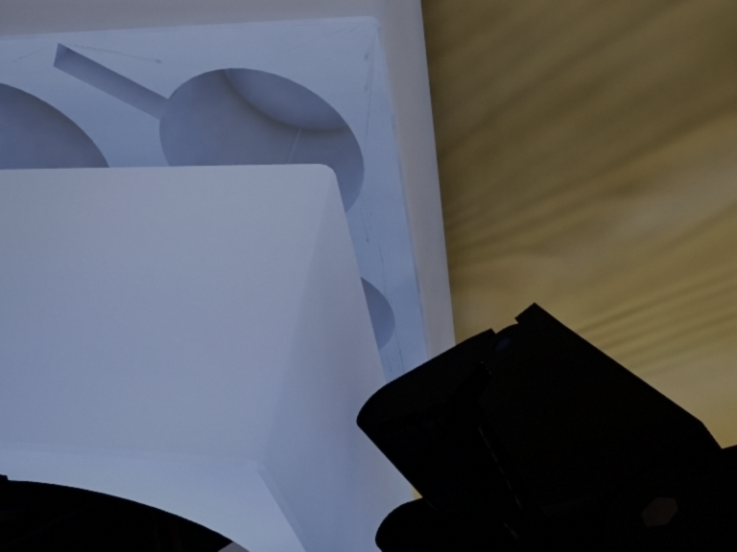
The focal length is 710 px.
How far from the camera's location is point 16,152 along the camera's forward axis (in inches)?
9.39

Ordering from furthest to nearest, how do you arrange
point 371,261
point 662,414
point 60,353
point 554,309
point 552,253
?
point 554,309
point 552,253
point 371,261
point 60,353
point 662,414

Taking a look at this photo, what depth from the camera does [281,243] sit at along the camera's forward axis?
0.111 m

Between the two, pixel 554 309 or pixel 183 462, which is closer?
pixel 183 462

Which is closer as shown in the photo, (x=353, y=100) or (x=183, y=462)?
(x=183, y=462)

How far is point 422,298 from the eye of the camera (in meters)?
0.228

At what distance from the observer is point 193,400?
3.71 inches

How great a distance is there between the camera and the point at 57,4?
0.183 meters

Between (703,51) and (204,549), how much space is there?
0.618 ft

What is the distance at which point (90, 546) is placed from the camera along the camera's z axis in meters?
0.110

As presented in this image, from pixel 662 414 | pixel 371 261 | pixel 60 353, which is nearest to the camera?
pixel 662 414

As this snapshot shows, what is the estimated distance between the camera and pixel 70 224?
0.121 m

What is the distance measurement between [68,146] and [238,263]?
0.564ft

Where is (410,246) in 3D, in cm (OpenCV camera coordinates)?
(1.2, -0.9, 20.7)

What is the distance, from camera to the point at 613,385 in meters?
0.089

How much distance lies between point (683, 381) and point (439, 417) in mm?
251

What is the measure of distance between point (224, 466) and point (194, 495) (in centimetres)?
1.3

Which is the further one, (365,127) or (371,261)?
(371,261)

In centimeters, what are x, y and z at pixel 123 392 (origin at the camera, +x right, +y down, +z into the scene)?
(-3.3, 1.6, 9.7)

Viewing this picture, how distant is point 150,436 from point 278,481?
18 millimetres

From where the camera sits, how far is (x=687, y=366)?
320 mm

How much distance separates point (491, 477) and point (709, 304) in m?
0.204

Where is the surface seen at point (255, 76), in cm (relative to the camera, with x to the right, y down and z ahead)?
(-3.7, -6.5, 23.2)
